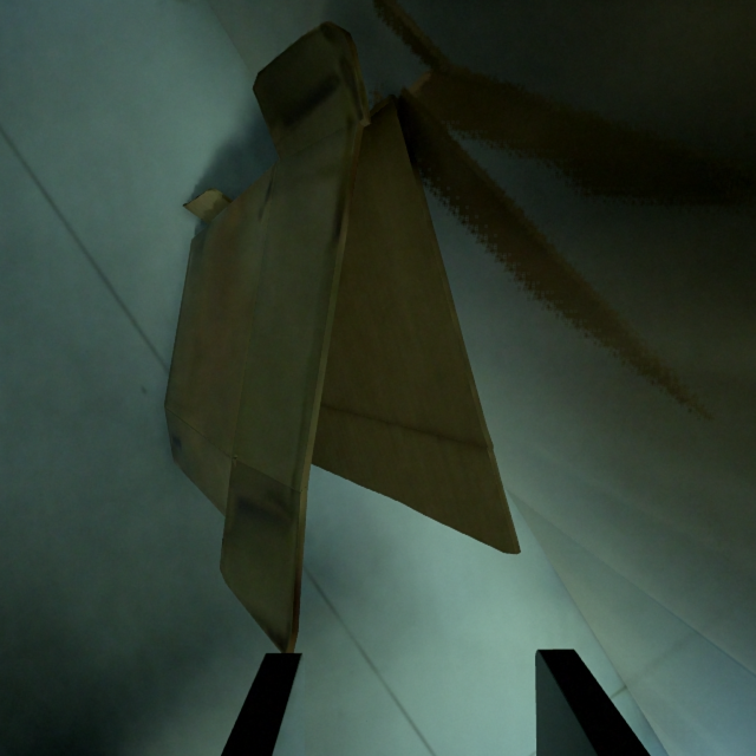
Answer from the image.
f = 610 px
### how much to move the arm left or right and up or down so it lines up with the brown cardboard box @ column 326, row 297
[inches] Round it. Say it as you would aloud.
One inch left, then three inches up.

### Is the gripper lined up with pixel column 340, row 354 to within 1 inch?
No.

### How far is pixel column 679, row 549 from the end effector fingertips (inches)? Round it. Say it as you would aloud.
Six inches.

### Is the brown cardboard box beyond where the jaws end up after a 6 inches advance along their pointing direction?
No.

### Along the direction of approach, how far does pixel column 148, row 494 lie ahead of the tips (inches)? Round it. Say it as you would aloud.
Fifteen inches.

